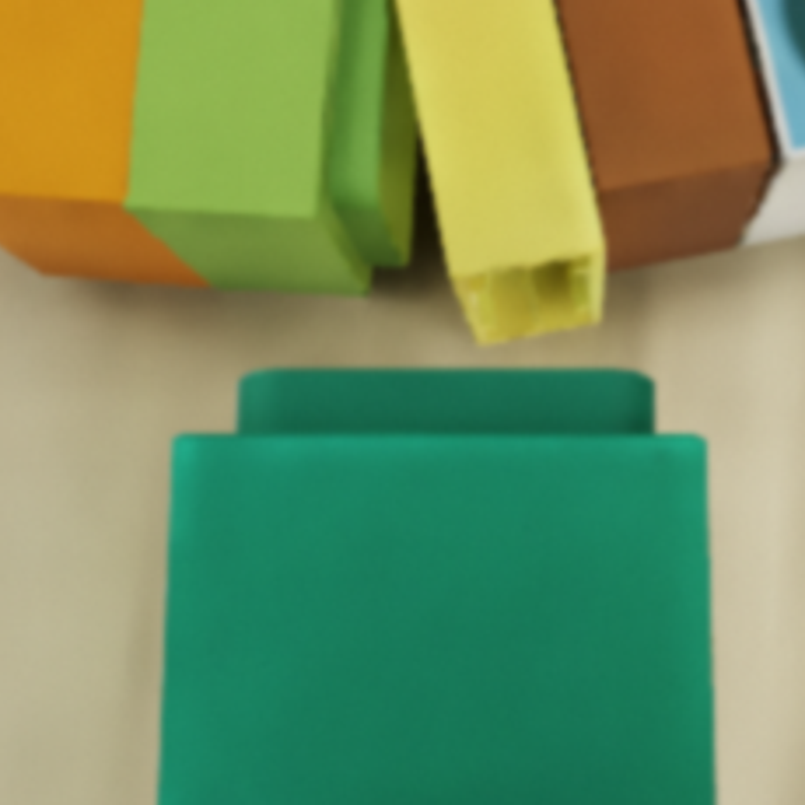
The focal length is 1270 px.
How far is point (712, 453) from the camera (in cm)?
15.6
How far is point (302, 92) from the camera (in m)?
0.13
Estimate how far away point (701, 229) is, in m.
0.15
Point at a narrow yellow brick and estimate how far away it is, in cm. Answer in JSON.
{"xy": [491, 106], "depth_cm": 12.9}
